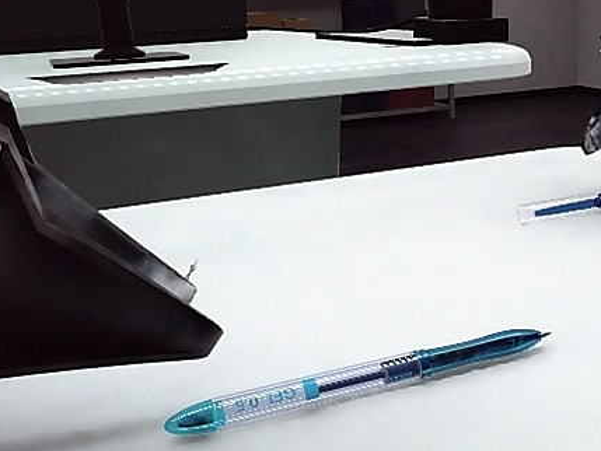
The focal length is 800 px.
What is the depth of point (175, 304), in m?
0.21
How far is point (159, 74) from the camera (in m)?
0.59
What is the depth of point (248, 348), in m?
0.31
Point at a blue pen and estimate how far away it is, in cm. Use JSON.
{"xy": [229, 406], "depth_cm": 24.7}
